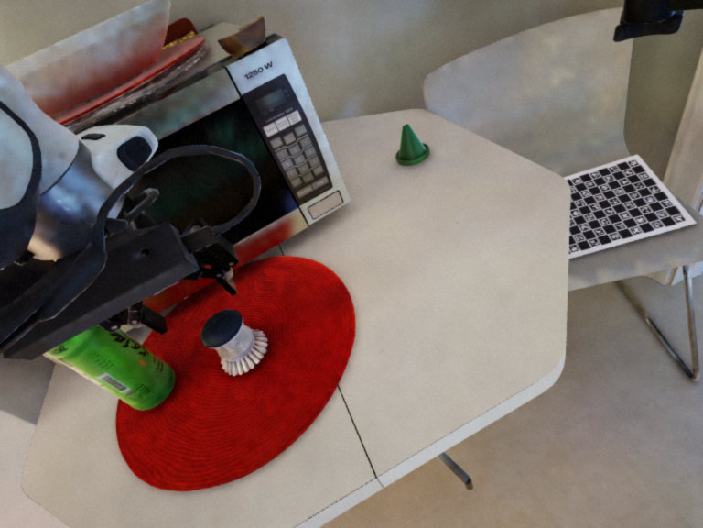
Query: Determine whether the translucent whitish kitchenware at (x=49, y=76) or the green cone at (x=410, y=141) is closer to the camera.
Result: translucent whitish kitchenware
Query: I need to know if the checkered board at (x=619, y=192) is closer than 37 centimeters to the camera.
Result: no
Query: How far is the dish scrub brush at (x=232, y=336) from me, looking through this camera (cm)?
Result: 46.6
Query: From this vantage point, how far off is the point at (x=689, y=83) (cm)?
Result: 83.5
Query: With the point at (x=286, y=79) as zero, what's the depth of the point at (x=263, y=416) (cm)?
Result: -6.9
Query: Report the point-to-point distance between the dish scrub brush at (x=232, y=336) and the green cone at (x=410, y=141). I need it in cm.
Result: 49.4
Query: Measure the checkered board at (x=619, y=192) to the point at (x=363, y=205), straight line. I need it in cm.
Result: 56.4
